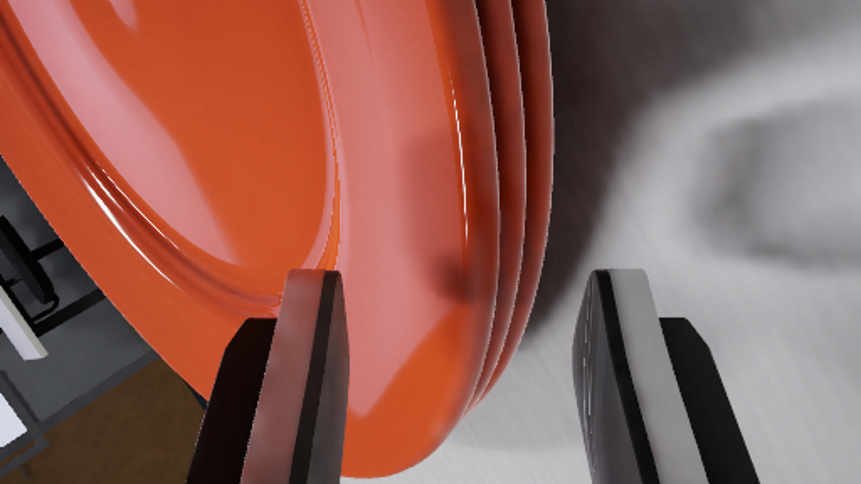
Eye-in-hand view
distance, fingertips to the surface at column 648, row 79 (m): 0.04
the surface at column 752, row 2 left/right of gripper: right
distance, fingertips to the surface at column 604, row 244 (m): 0.03
